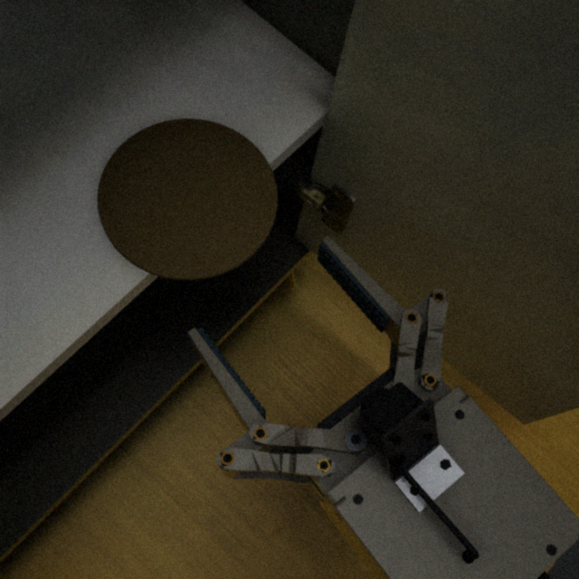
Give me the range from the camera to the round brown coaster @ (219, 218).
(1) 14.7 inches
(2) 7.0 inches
1
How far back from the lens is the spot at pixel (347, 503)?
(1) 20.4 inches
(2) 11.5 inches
2
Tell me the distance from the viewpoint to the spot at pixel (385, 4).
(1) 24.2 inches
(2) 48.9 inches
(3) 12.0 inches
3
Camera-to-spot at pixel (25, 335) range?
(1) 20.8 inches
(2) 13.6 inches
2
